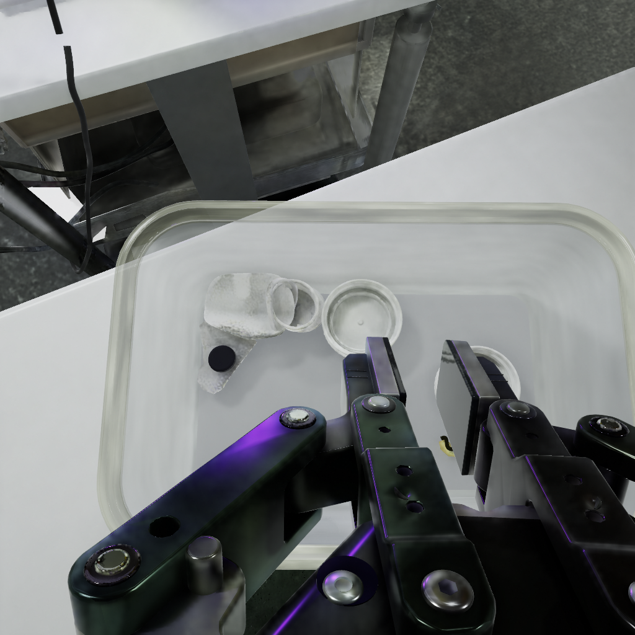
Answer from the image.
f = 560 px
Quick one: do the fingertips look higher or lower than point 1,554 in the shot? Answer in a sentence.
The fingertips are higher in the shot.
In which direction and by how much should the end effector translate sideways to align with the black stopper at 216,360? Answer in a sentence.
To line the gripper up with the black stopper at 216,360, it needs to move 6.9 cm to the left.
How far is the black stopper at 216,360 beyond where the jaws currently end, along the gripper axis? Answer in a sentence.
Projected onto the approach axis, the distance from the fingertips to the black stopper at 216,360 comes to 4.7 cm.
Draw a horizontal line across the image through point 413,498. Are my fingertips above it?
Yes.
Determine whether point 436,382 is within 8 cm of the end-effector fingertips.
yes
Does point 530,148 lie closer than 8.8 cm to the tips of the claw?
no
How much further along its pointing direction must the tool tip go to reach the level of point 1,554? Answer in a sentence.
The forward offset of point 1,554 from the gripper's fingertips along the gripper's axis is 1.5 cm.
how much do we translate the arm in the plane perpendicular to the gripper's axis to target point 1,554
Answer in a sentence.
Getting the TCP in line with point 1,554 takes 15.0 cm to the left and 8.8 cm down.
